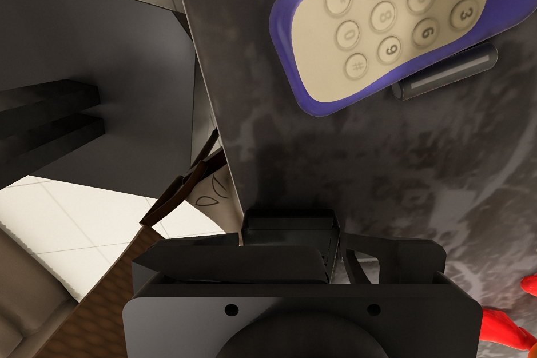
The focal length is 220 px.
wrist cam up-down from the gripper axis to pixel (454, 219): Up: 7 mm
finger-to-pixel (493, 351) gap: 414 mm
forward TCP travel left to pixel (209, 183): 316 mm
pixel (209, 183) sideways distance from gripper: Left: 163 mm
